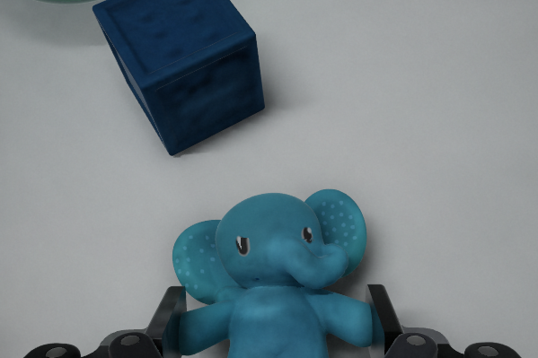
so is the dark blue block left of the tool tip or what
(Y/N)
Y
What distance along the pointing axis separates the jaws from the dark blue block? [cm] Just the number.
4.8
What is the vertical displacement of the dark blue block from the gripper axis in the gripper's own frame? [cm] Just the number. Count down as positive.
-8.1
